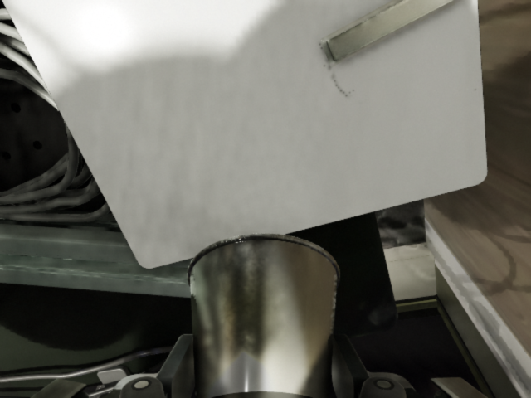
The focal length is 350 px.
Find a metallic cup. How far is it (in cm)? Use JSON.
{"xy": [274, 287], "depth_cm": 13.1}
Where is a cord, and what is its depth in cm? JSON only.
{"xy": [2, 378], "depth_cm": 32.6}
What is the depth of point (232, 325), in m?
0.125
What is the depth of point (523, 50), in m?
0.450
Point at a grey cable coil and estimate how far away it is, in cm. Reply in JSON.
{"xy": [61, 196], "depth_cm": 22.5}
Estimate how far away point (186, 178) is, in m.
0.186
